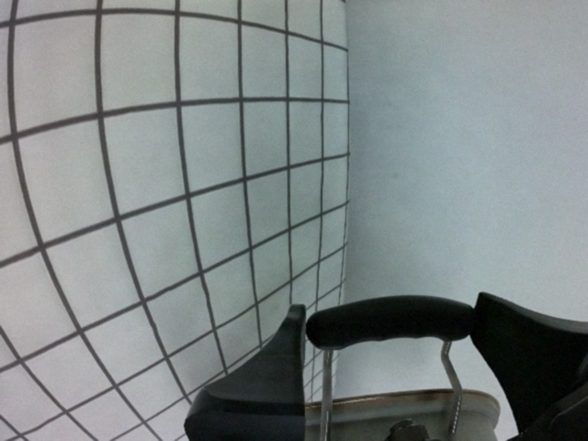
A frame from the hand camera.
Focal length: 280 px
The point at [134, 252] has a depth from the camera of 12.0 cm.
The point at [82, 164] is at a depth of 9.0 cm.
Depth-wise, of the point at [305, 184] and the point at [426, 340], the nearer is the point at [305, 184].
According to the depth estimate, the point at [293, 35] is 15.8 cm from the camera.
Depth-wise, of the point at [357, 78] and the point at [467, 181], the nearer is the point at [467, 181].
